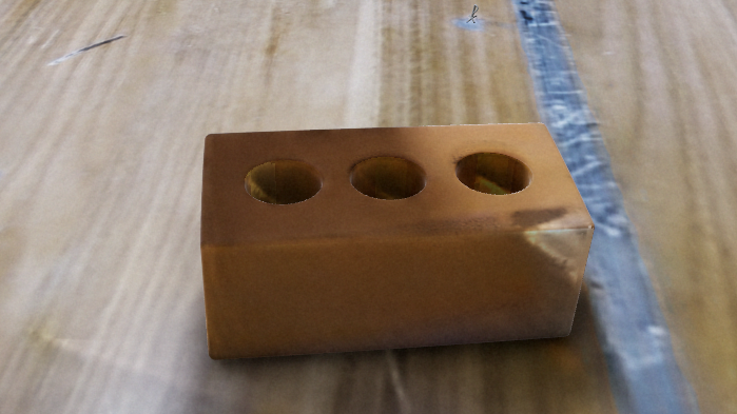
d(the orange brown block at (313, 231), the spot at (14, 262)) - 4.1 inches
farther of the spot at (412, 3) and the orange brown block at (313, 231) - the spot at (412, 3)
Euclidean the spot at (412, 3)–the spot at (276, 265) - 9.7 inches
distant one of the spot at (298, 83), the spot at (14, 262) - the spot at (298, 83)
